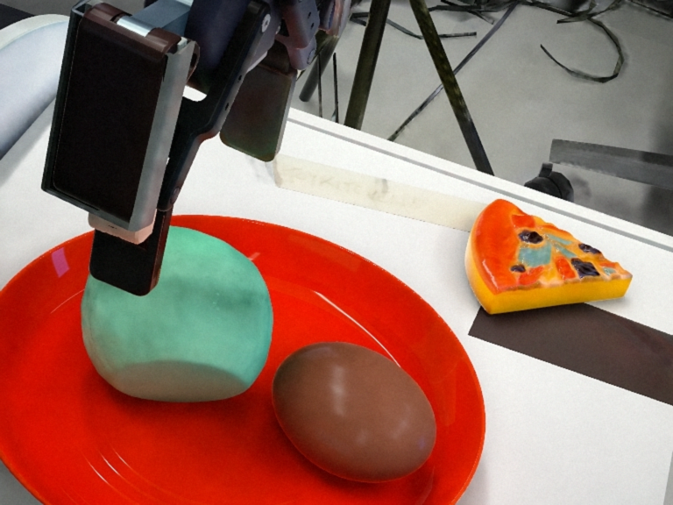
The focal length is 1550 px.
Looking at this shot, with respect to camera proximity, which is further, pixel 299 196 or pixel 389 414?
pixel 299 196

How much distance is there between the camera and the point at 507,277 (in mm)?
635

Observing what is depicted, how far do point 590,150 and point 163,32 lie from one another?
5.683 ft

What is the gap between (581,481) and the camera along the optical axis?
0.574m

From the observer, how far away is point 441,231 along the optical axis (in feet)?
2.217

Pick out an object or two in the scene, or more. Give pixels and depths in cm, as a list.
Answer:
- brown oval toy [357,416]: 52.5 cm
- pizza slice [537,260]: 64.6 cm

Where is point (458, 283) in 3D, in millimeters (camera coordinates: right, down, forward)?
(51, 13, 650)

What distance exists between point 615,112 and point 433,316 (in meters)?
1.833

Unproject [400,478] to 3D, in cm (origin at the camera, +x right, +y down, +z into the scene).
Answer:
(2.2, 7.8, 53.6)

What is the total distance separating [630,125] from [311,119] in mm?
1699

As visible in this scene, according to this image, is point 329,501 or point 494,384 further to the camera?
point 494,384

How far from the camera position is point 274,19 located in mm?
481

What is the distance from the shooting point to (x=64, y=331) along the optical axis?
0.576 m

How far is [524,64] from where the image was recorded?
2428 mm

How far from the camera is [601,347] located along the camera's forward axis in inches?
25.04

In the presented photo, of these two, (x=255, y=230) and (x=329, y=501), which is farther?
(x=255, y=230)

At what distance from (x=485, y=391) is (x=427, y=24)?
121.2 cm

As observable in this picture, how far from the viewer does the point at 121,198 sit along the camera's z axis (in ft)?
1.403
